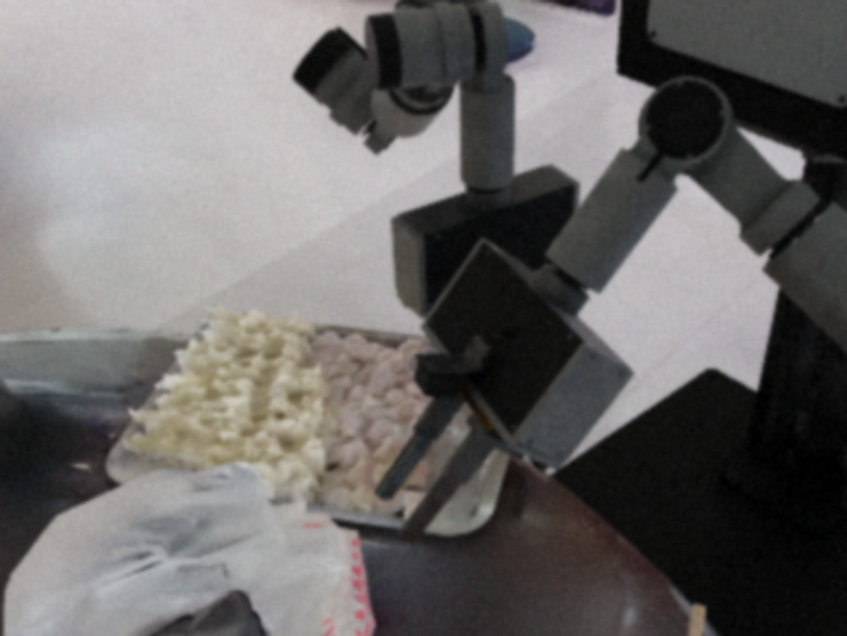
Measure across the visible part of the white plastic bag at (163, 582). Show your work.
Actual size ≈ 27.3 cm
Edge pixels: (8, 580), (366, 586)
Size in pixels = sqrt((366 - 8)^2 + (586 - 580)^2) = 358 px
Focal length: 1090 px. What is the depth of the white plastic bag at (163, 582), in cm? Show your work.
Distance = focal length * actual size / size in pixels = 1090 * 27.3 / 358 = 83.1 cm
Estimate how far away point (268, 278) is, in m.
2.60
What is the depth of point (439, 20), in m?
0.78
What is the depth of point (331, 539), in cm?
79.8
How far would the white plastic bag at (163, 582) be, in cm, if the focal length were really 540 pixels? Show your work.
Distance = focal length * actual size / size in pixels = 540 * 27.3 / 358 = 41.2 cm
